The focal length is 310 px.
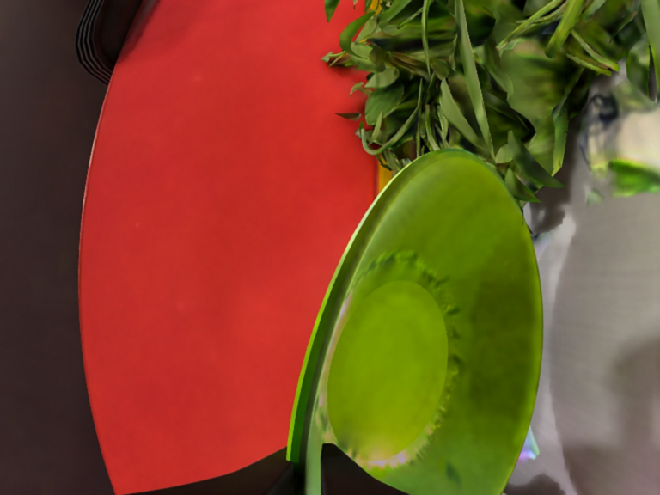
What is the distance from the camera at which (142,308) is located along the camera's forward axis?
0.248m

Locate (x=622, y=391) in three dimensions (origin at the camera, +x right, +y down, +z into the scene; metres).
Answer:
(0.149, 0.073, 0.095)

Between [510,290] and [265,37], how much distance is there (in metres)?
0.320

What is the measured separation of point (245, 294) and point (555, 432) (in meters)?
0.259

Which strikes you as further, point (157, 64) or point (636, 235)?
point (157, 64)

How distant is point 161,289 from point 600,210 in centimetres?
33.3

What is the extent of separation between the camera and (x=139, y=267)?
251mm

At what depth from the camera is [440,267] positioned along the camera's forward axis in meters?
0.151

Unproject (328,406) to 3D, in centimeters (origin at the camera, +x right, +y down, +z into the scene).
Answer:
(0.0, 6.1, 10.8)

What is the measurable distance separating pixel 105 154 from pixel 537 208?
1.319ft

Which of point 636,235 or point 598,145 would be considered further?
point 598,145

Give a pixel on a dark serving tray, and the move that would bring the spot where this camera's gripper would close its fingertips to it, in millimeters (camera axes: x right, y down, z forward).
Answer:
(92, 21), offset (-284, -328, 160)

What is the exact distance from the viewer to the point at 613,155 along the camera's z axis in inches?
4.35

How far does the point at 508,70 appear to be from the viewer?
11.9 centimetres

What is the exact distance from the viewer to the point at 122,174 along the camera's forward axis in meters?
0.257

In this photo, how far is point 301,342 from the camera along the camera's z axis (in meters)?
0.248

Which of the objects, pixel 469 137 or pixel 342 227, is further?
pixel 342 227

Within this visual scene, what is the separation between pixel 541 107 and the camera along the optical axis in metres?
0.128
